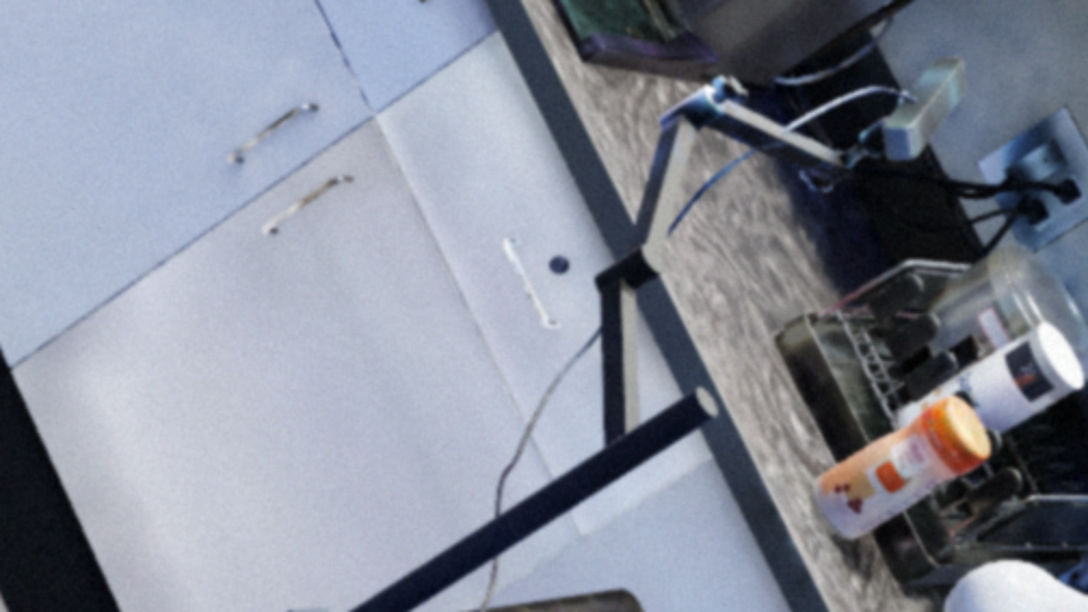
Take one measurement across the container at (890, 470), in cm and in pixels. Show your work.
True span ≈ 7.2 cm
Edges: (860, 450), (899, 512)
Span in the image = √((899 − 860)² + (512 − 450)²) = 73 px
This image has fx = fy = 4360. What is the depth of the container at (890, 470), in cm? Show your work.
Depth = focal length × true span ÷ span in the image = 4360 × 7.2 ÷ 73 = 430.0 cm
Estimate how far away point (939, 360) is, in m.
4.361
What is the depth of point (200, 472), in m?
4.574
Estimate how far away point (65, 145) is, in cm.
465.9
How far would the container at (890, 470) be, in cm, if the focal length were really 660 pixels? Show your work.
Depth = focal length × true span ÷ span in the image = 660 × 7.2 ÷ 73 = 65.1 cm
